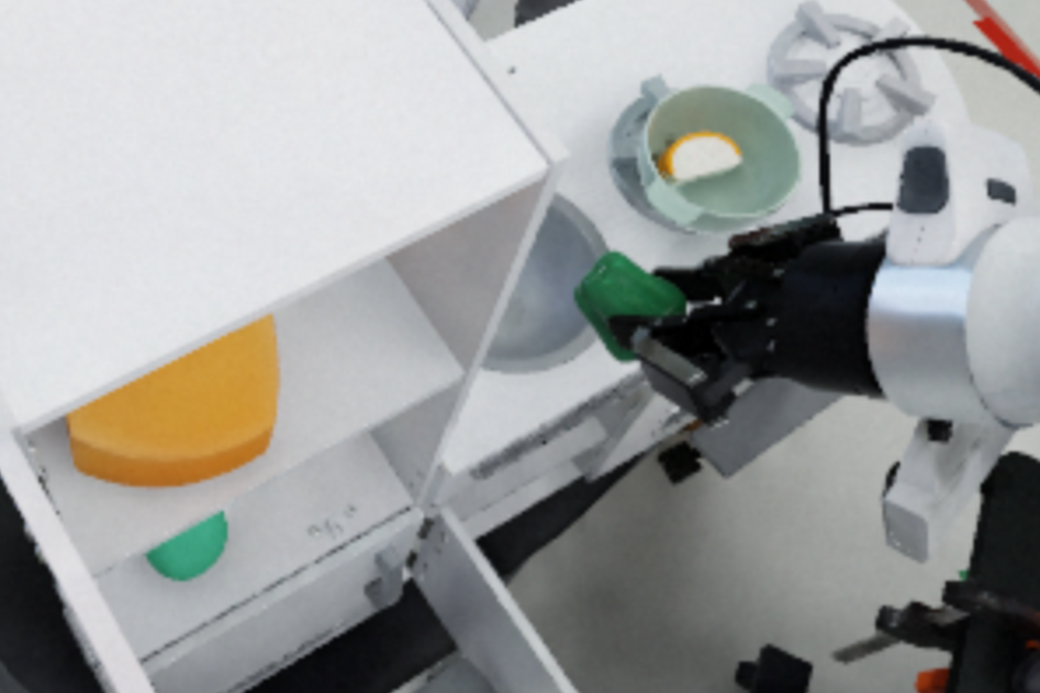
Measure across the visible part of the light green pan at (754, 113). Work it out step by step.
Actual size ≈ 12.6 cm
Edge pixels: (638, 159), (801, 159)
Size in the image = 801 - 638 = 163 px
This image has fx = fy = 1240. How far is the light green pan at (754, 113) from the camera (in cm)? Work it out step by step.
Distance = focal length × actual size / size in the image = 1240 × 12.6 / 163 = 95.9 cm
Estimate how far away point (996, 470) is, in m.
1.040
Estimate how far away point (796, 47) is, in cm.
104.7
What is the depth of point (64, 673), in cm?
117.1
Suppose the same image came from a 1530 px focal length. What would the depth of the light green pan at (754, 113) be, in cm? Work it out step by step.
Distance = focal length × actual size / size in the image = 1530 × 12.6 / 163 = 118.3 cm
